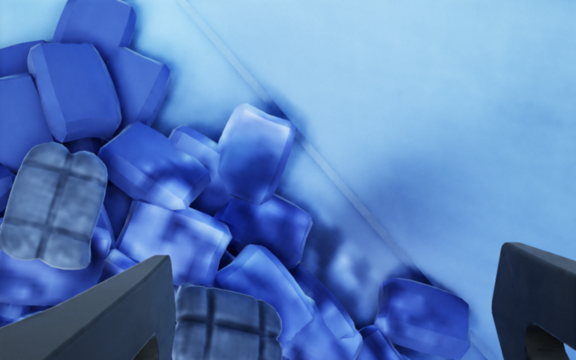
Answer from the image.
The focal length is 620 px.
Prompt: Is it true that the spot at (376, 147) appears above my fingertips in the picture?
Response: yes

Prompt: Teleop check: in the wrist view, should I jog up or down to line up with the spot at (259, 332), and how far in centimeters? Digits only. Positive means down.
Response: +10.9

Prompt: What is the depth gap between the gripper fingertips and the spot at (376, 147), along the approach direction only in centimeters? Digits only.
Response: 17.8

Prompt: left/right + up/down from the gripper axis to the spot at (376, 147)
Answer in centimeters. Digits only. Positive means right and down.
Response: (+3.3, +4.9)

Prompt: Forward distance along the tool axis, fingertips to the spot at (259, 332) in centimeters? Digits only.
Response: 11.9

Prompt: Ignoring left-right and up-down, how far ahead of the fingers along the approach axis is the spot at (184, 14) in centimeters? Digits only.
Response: 25.3

